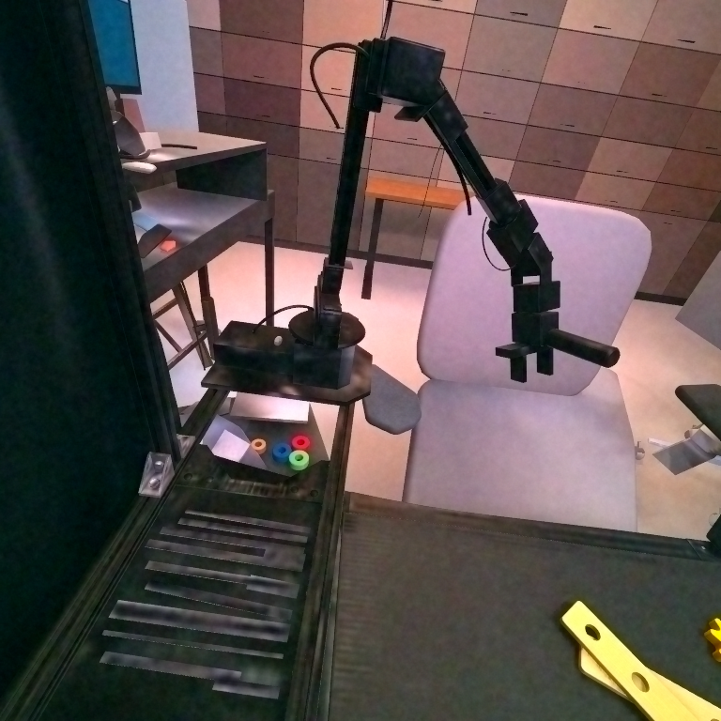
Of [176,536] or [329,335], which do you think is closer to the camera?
[176,536]

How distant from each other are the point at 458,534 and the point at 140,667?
0.278 m

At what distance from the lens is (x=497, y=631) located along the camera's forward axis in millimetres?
300

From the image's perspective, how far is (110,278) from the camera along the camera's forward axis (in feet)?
0.826

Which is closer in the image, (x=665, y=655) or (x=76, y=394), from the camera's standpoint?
(x=76, y=394)

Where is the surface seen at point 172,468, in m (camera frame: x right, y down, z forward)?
(-0.183, 0.105, 0.355)

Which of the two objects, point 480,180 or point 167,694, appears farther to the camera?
point 480,180

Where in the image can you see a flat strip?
[682, 696]

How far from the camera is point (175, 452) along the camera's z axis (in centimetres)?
36.4

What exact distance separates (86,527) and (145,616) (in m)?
0.110

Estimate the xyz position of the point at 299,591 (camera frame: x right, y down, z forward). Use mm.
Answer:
(-52, 194, 307)

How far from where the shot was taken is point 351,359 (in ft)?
1.584

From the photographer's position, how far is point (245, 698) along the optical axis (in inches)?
9.74

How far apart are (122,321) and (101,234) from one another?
0.064m

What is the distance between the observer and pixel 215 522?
1.139ft

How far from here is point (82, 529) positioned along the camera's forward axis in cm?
32.8

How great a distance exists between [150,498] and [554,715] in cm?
36.2

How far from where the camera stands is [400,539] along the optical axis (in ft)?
1.168
